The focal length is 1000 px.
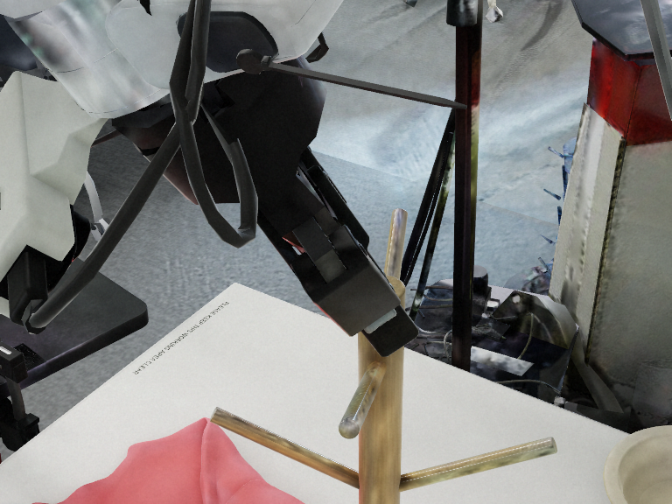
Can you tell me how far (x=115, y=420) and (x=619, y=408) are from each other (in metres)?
1.03

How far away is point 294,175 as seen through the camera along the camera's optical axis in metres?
0.39

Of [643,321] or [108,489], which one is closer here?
[108,489]

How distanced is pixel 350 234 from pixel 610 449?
0.66m

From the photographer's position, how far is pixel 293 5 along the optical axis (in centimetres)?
30.4

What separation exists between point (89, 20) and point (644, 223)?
1344 mm

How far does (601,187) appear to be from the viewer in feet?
5.04

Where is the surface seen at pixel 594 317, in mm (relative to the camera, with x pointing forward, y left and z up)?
(1627, -419, -106)

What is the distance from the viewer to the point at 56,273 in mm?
335

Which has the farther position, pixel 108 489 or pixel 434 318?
pixel 434 318

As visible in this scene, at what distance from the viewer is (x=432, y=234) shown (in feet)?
4.64

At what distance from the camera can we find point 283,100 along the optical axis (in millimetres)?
378

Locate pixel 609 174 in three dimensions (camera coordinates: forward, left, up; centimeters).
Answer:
(151.1, -41.2, 11.7)

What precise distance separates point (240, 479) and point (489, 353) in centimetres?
74.7

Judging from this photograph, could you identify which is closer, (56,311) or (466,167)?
(56,311)

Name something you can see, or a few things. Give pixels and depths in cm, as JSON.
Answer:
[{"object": "wooden mug tree", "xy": [374, 476], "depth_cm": 52.9}]

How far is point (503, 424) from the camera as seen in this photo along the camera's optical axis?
3.246 ft

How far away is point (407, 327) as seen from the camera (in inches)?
18.48
